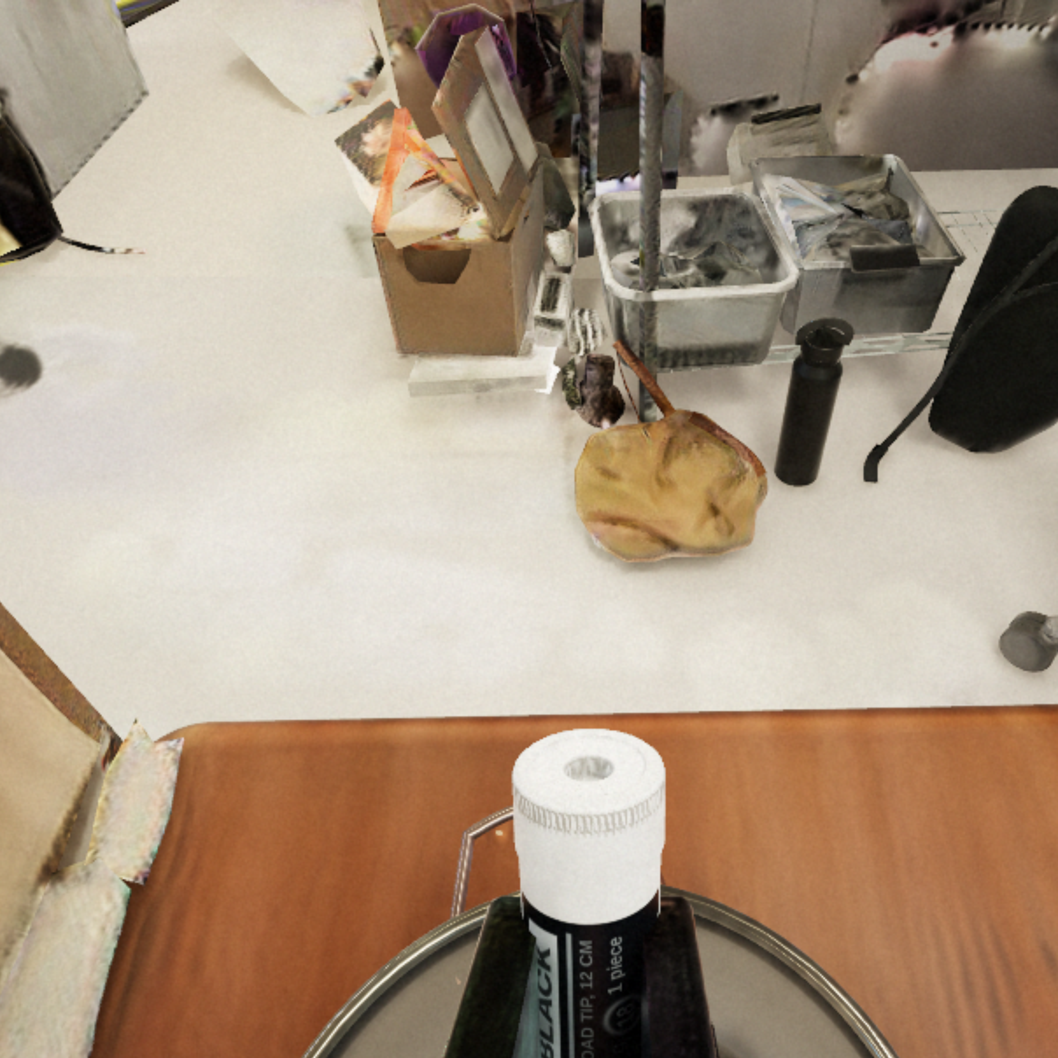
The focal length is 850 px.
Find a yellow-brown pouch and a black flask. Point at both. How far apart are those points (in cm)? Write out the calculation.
Yellow-brown pouch: pixel (643, 517), depth ~ 127.7 cm
Black flask: pixel (806, 442), depth ~ 138.4 cm
Offset in the image plane ~ 29.8 cm
Depth offset = 138.4 - 127.7 = 10.7 cm
Total distance = sqrt(offset in the image plane**2 + depth offset**2) = sqrt(29.8**2 + 10.7**2) = 31.7 cm
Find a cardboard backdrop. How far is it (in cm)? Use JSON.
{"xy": [18, 1043], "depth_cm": 17.6}
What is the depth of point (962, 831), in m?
0.212
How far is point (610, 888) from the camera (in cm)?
9.7
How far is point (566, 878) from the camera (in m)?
0.095
